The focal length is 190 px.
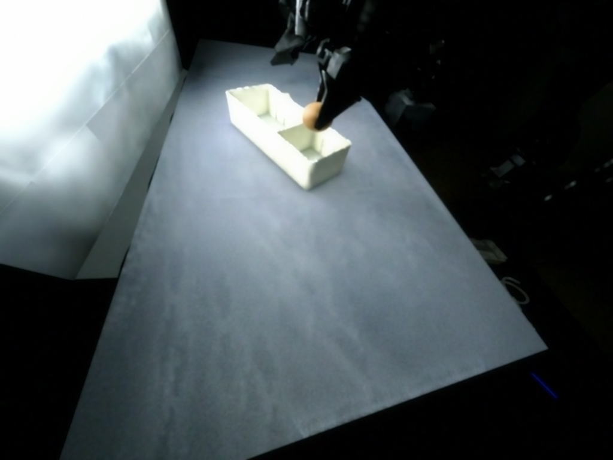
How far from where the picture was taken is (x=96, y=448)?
0.550ft

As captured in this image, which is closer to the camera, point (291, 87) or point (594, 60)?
point (594, 60)

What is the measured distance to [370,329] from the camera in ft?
0.846

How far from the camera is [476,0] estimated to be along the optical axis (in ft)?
3.628

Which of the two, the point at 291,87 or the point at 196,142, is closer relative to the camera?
the point at 196,142

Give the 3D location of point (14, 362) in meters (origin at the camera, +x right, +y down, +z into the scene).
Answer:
(-1.101, 0.498, 0.707)

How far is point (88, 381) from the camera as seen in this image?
18.9cm

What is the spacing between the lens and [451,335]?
0.271 m

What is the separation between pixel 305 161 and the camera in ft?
1.102

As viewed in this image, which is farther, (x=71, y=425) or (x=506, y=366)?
(x=506, y=366)

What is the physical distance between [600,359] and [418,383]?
0.967 metres

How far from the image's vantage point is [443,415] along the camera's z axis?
59.6cm

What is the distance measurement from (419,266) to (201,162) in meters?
0.462

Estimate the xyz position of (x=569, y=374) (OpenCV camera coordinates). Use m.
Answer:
(0.821, 0.452, 0.586)

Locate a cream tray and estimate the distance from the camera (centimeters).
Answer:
(251, 103), 47.5 centimeters

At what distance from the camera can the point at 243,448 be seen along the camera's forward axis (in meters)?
0.181

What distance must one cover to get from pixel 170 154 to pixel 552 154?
0.791m

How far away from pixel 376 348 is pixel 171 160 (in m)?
0.483
